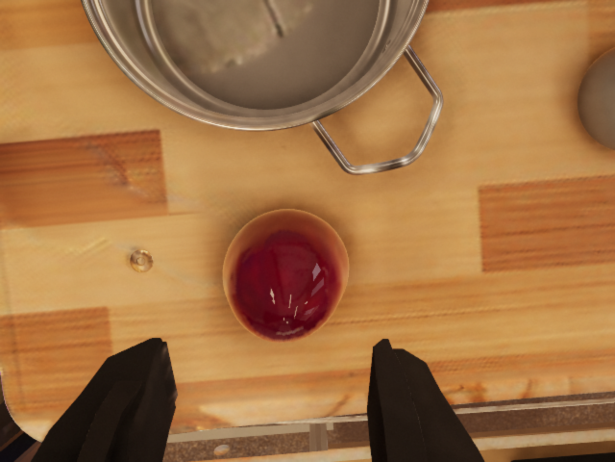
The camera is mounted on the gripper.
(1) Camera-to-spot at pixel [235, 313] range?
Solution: Approx. 5.1 in.
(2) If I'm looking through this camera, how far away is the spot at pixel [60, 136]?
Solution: Approx. 6.1 in.
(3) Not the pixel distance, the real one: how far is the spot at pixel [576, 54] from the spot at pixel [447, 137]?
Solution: Approx. 2.0 in.
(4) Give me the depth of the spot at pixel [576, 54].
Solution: Approx. 6.0 in.
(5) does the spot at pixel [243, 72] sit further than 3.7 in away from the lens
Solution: Yes.
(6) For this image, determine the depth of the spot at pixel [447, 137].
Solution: Approx. 6.1 in.
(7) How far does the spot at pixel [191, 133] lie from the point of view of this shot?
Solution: Approx. 6.1 in.
